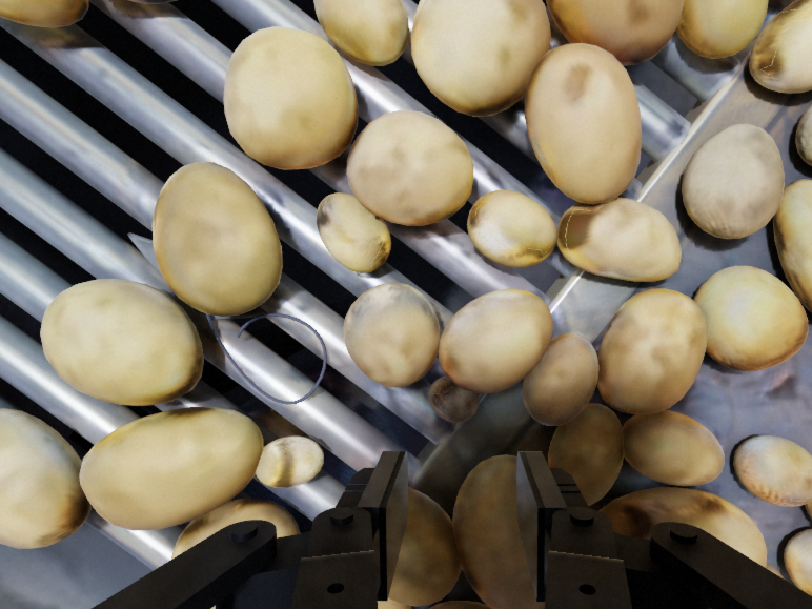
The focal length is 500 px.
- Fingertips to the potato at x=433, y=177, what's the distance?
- 4 inches
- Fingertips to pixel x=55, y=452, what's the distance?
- 7 inches
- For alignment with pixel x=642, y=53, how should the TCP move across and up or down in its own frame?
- 3 inches right, 6 inches up
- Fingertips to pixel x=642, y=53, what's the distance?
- 6 inches
